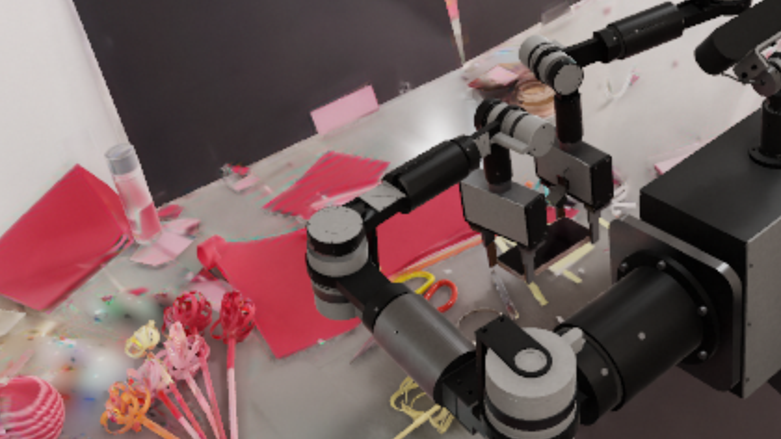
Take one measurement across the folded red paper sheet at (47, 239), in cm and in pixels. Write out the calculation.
Physical size ≈ 17.9 cm
Edge pixels: (22, 214), (88, 280)
Apparent size = √((88 - 22)² + (280 - 214)²) = 93 px
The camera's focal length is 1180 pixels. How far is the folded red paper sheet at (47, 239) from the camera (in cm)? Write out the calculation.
Distance = focal length × physical size / apparent size = 1180 × 17.9 / 93 = 227.1 cm
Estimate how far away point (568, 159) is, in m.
1.892
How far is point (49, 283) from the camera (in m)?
2.200
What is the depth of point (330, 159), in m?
2.421
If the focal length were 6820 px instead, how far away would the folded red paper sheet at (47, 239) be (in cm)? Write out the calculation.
Distance = focal length × physical size / apparent size = 6820 × 17.9 / 93 = 1312.7 cm
